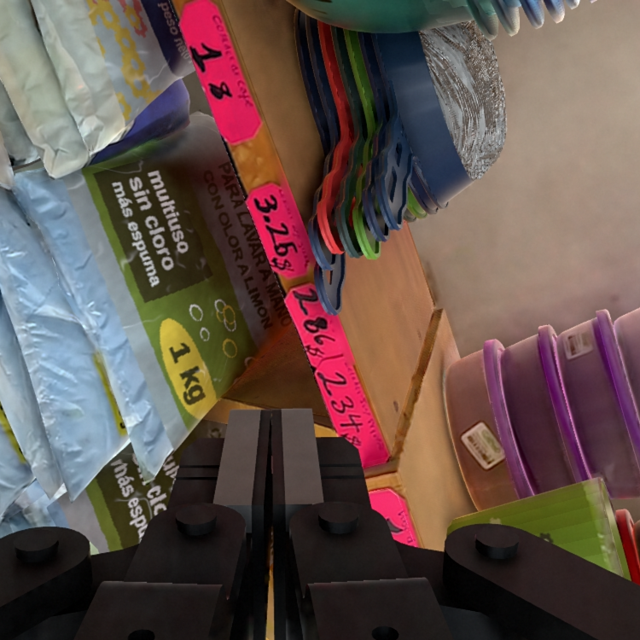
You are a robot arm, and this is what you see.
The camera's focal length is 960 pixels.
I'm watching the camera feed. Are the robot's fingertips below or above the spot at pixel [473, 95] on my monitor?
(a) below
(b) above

a

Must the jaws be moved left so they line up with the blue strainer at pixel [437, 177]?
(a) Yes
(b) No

b

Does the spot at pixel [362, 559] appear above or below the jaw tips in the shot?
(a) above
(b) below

b

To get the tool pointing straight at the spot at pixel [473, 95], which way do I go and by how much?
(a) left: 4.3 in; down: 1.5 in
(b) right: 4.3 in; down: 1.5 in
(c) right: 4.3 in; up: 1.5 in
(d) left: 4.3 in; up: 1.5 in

c

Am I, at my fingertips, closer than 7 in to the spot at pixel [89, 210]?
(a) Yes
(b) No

b

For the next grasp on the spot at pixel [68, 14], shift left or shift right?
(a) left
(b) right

a

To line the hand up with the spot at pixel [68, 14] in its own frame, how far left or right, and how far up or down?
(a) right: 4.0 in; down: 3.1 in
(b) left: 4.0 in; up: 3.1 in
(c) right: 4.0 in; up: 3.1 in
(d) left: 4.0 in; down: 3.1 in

b

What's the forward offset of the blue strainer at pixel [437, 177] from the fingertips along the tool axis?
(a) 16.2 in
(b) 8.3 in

a

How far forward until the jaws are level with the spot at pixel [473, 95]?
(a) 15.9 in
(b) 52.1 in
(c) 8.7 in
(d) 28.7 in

a

